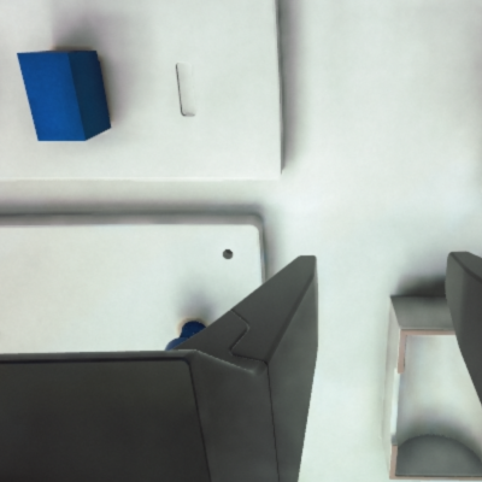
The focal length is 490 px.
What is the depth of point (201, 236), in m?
0.152
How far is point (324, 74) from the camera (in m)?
0.141
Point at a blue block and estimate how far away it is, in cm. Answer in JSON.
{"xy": [60, 113], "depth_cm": 12.0}
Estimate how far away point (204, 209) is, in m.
0.158
